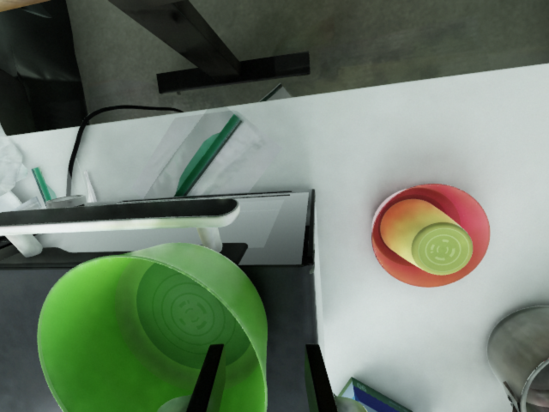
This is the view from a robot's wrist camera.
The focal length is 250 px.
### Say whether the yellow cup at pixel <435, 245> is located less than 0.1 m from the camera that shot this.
no

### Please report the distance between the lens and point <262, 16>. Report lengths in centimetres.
99.3 cm

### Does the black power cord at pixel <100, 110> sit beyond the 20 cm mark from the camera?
yes

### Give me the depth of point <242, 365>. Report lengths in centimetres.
16.1 cm

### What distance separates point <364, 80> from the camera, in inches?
38.2 in

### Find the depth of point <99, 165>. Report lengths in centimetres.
38.9 cm

